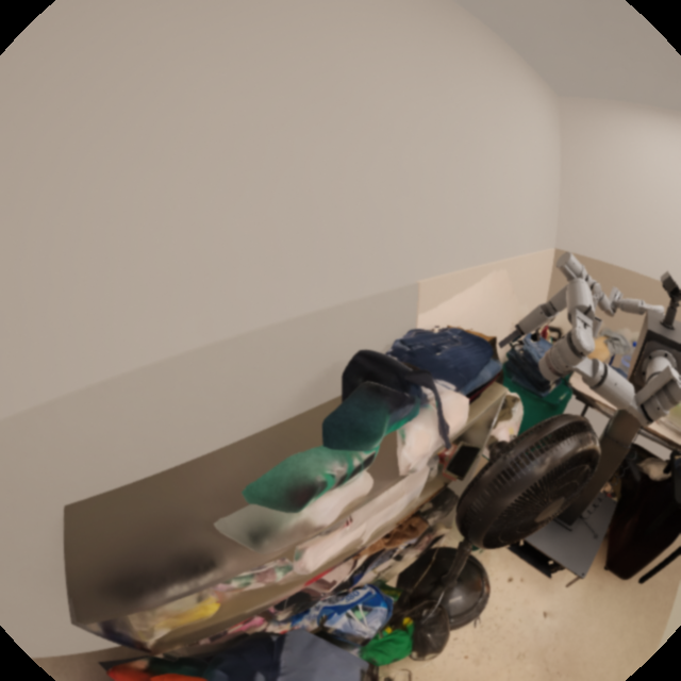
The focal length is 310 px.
Q1. What depth would a depth sensor at the camera report for the dark cloth at [393, 407]? Use cm. Roughly is fine. Number only.
A1. 56

Q2. Between the spot at [474, 491] and the jeans at [455, 348], which is at greater depth?
A2. jeans at [455, 348]

Q3. Is distance camera to the spot at [312, 452] smaller than 20 cm? (yes/no)
A3. No

Q4. Is distance camera to the spot at [405, 647] smaller than 30 cm? (yes/no)
A4. No

Q5. Estimate, in the real 3D scene, the distance from the dark cloth at [393, 407] to the spot at [285, 478]. Use cm. Roughly is fine. Number only.
A5. 24

Q6. Which is the far one, the spot at [561, 558] or the spot at [332, 537]?
A6. spot at [561, 558]

Q7. How far from the camera would you say the spot at [514, 494] is? Use cm. Roughly is fine. Number only.
A7. 52

